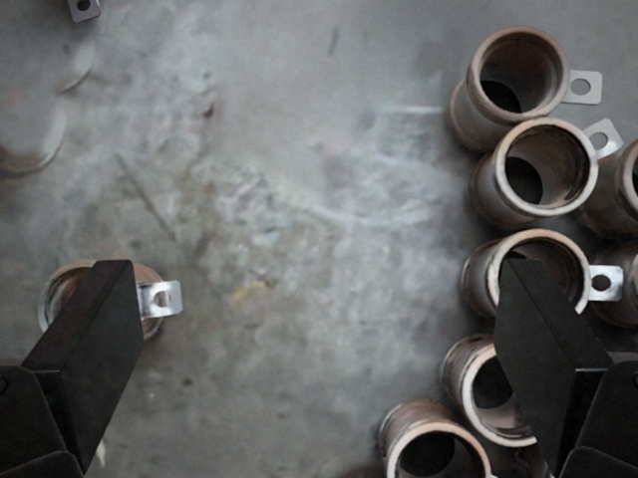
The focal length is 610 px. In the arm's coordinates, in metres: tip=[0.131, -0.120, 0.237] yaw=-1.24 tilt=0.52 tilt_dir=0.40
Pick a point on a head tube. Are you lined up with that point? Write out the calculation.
Head tube: at (93, 9)
Spot straight below the gripper: (336, 284)
Gap right in the image ≈ -0.172 m
Gap up in the image ≈ 0.193 m
Image right, in the arm's axes = (cos(yaw), sin(yaw)) = (cos(-1.24), sin(-1.24)) = (0.325, -0.946)
Image up, in the arm's axes = (-sin(yaw), cos(yaw)) = (0.946, 0.325)
Move = gap right * image right + gap up * image up = -0.172 * (0.325, -0.946) + 0.193 * (0.946, 0.325) = (0.127, 0.225) m
Target = tip + move = (0.131, -0.120) + (0.127, 0.225) = (0.258, 0.105) m
Length of the move = sqrt(0.127^2 + 0.225^2) = 0.258 m
Lined up (within 0.02 m)? 0.258 >= 0.02, so no
